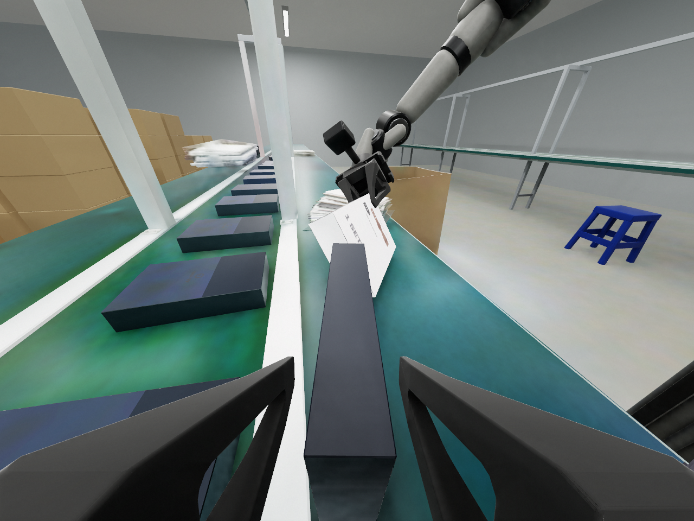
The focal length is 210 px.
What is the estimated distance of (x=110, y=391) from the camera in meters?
0.20

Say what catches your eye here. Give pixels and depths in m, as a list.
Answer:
- black box (348, 387): 0.094 m
- dark navy box (199, 230): 0.444 m

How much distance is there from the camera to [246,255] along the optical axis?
35.5cm

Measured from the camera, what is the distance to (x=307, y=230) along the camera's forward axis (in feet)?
1.72

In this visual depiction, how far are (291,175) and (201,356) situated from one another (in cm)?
44.1

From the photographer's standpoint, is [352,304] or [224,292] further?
[224,292]

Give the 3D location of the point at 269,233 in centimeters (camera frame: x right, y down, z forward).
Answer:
(-16.7, -5.9, 45.9)

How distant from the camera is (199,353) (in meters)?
0.23

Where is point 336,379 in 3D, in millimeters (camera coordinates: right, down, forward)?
(-5, 55, 97)

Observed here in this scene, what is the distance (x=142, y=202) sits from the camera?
1.596 ft

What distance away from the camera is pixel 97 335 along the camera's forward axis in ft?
0.82

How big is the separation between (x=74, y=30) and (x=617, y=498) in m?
0.70

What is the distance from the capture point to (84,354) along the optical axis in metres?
0.23

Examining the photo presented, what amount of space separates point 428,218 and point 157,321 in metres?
1.00

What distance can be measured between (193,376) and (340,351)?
191 millimetres

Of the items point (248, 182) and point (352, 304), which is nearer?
point (352, 304)

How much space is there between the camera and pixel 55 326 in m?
0.26

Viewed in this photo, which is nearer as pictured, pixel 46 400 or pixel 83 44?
pixel 46 400
